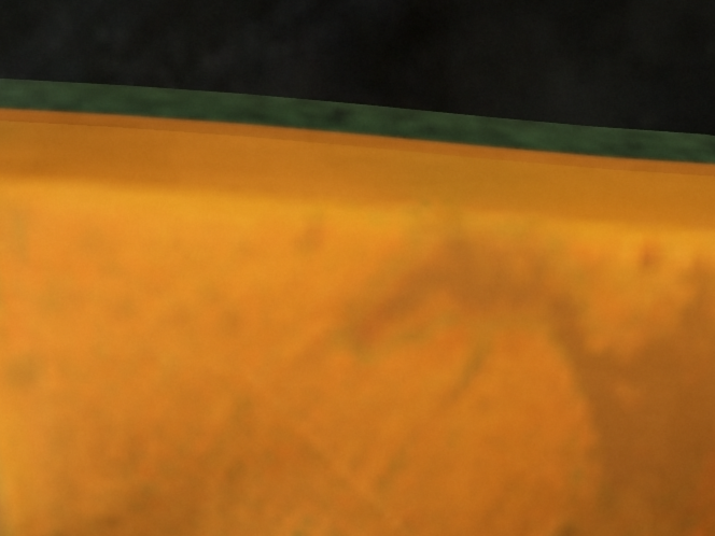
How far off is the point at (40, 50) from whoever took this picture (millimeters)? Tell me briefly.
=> In camera coordinates, the point at (40, 50) has a depth of 163 mm.
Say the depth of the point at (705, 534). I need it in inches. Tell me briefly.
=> The point at (705, 534) appears at a camera distance of 3.6 in.
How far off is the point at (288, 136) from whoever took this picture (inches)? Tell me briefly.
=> The estimated depth of the point at (288, 136) from the camera is 3.4 in.
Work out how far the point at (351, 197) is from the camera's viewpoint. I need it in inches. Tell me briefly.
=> The z-distance from the camera to the point at (351, 197) is 3.1 in.
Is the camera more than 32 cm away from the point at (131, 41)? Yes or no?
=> no
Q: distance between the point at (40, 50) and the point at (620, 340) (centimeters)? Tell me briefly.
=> The point at (40, 50) and the point at (620, 340) are 11.3 cm apart.
